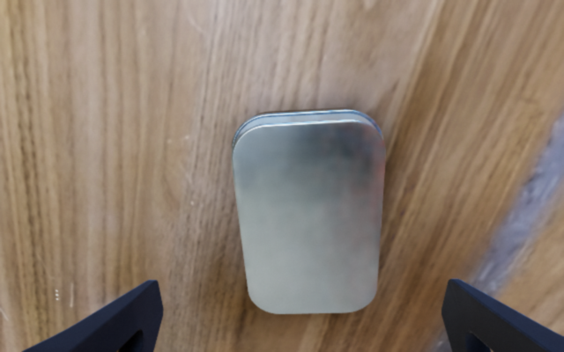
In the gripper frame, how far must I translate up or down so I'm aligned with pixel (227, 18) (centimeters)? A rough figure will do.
up: 8 centimetres

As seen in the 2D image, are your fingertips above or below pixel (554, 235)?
below

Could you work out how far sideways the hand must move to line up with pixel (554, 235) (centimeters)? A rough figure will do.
right: 13 centimetres

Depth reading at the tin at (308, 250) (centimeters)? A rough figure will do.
approx. 15 centimetres

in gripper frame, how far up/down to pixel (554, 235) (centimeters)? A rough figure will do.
down: 2 centimetres

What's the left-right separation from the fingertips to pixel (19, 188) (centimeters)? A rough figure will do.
left: 14 centimetres

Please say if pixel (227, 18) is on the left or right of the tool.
left

